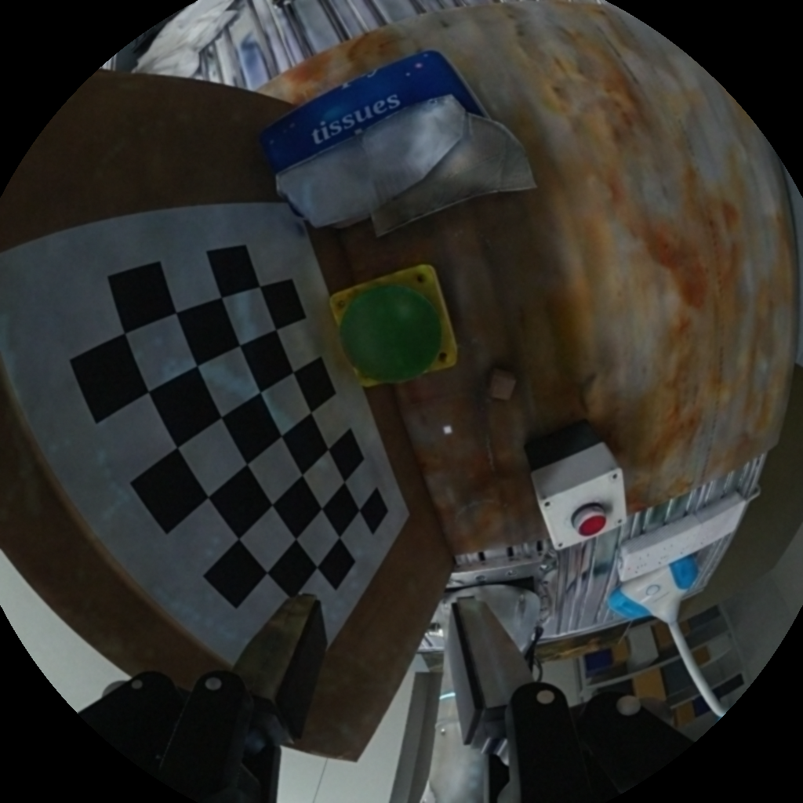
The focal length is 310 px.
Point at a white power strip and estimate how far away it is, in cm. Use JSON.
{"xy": [718, 514], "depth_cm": 25.7}
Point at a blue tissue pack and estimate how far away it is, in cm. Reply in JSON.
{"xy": [409, 73], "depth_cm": 10.9}
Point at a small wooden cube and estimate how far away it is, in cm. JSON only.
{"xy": [495, 383], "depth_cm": 25.1}
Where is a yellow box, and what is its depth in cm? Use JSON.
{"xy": [407, 328], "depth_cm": 16.9}
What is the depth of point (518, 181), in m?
0.15
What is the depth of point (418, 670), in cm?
113.5
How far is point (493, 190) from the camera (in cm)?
15.7
